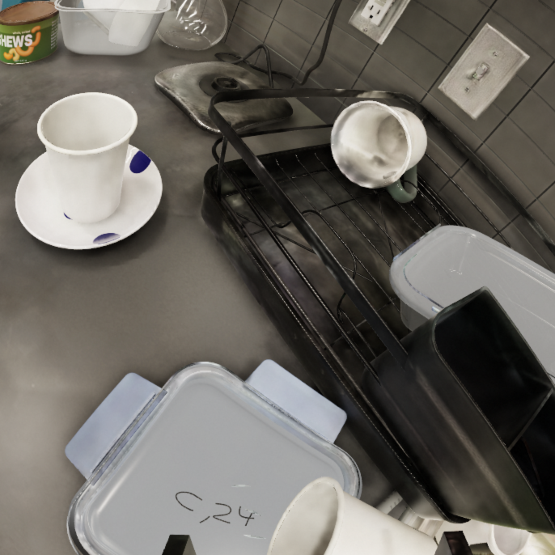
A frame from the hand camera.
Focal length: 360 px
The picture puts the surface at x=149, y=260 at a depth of 29.8 centimetres.
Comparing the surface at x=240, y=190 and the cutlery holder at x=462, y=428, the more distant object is the surface at x=240, y=190.
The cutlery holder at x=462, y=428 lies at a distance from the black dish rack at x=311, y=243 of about 13.2 centimetres.
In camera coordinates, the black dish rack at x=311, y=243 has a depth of 20.6 centimetres.
